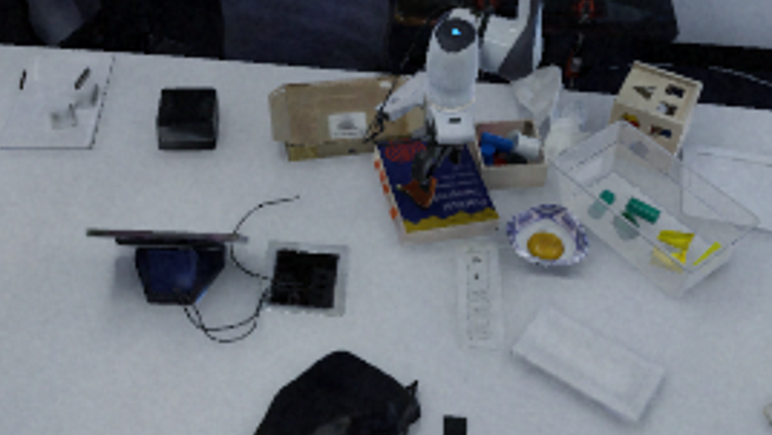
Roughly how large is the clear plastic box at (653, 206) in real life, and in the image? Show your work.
Physical size ≈ 33.6 cm
Edges: (577, 144), (722, 263)
Size in the image = √((722 − 577)² + (263 − 144)²) = 188 px
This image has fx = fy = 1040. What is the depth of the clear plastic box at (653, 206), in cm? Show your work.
Depth = focal length × physical size / size in the image = 1040 × 33.6 / 188 = 185.9 cm
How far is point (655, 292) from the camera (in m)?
1.872
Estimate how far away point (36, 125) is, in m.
2.198
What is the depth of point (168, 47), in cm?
247.3
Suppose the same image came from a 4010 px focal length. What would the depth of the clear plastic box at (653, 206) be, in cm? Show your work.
Depth = focal length × physical size / size in the image = 4010 × 33.6 / 188 = 716.7 cm
